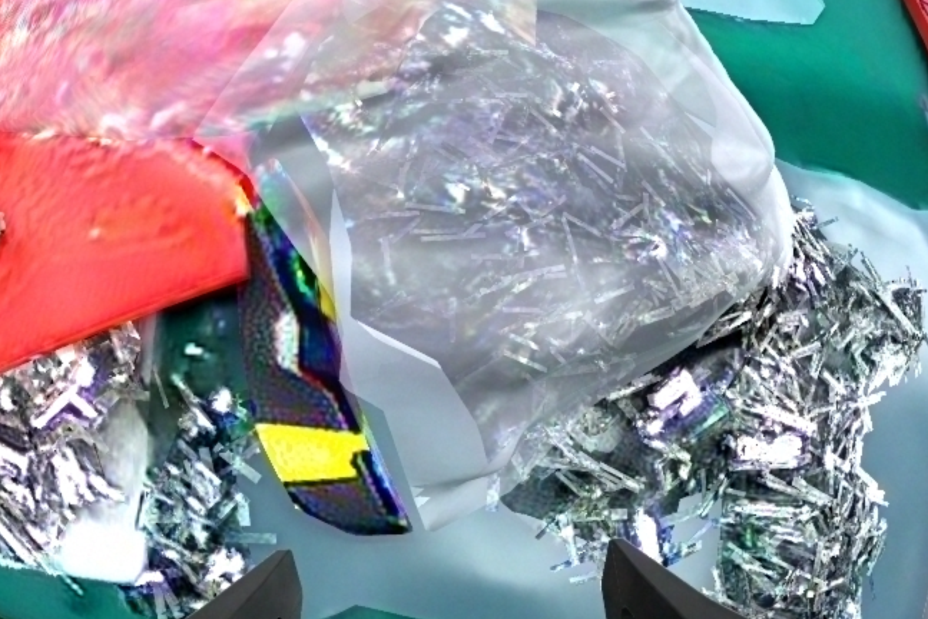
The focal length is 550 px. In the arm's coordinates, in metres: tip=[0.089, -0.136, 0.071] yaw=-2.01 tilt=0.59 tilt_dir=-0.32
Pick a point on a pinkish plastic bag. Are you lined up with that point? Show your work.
Pinkish plastic bag: pixel (50, 13)
Where the gripper would land: (476, 512)
Offset right in the image ≈ -0.225 m
Offset up in the image ≈ 0.275 m
Image right, in the arm's axes = (cos(yaw), sin(yaw)) = (cos(-2.01), sin(-2.01)) = (-0.425, -0.905)
Image up, in the arm's axes = (-sin(yaw), cos(yaw)) = (0.905, -0.425)
Move = offset right × image right + offset up × image up = -0.225 × (-0.425, -0.905) + 0.275 × (0.905, -0.425) = (0.345, 0.087) m
Goal = tip + move = (0.089, -0.136) + (0.345, 0.087) = (0.434, -0.049) m
Distance to move = √(0.345² + 0.087²) = 0.356 m
Lined up (within 0.02 m)? 0.356 ≥ 0.02, so no
